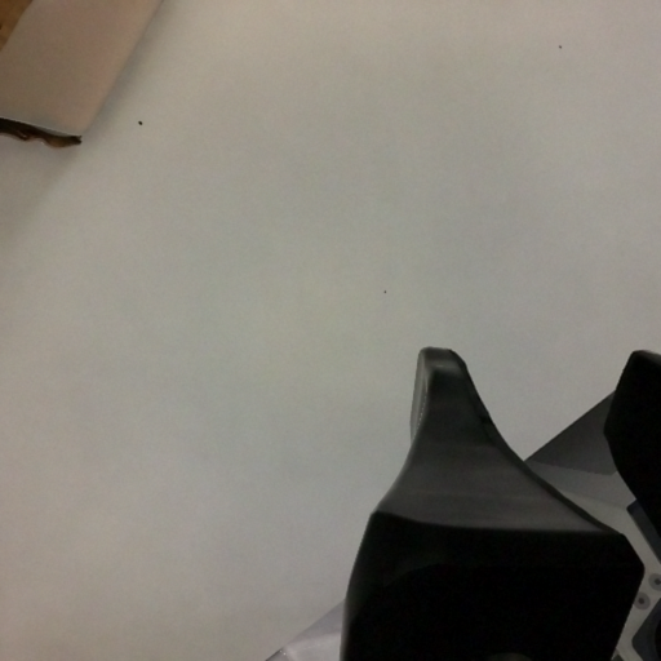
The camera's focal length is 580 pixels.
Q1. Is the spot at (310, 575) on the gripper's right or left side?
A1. left

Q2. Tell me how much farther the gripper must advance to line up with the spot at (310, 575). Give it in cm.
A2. about 11.1 cm

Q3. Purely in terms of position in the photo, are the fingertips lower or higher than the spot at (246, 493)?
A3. higher

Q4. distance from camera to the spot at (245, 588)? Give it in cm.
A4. about 29.6 cm

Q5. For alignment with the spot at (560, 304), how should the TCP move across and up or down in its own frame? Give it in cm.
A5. 7.8 cm right / 5.3 cm down

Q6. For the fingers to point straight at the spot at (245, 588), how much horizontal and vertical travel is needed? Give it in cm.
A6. 8.1 cm left / 18.4 cm down

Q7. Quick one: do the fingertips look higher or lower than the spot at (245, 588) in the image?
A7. higher

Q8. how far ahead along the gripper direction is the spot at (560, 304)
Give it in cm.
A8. about 15.9 cm

